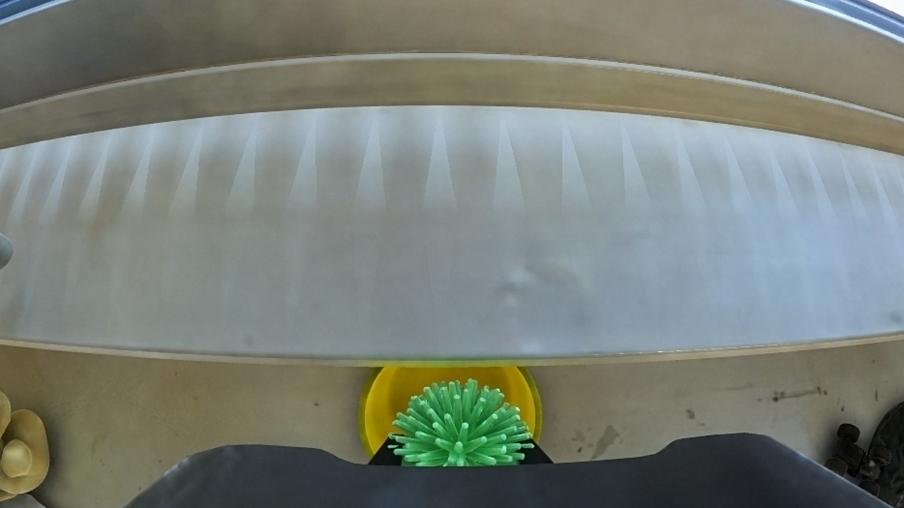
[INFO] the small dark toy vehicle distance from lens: 17.4 centimetres
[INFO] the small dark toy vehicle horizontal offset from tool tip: right: 18.8 centimetres
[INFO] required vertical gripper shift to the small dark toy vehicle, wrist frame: down: 5.3 centimetres
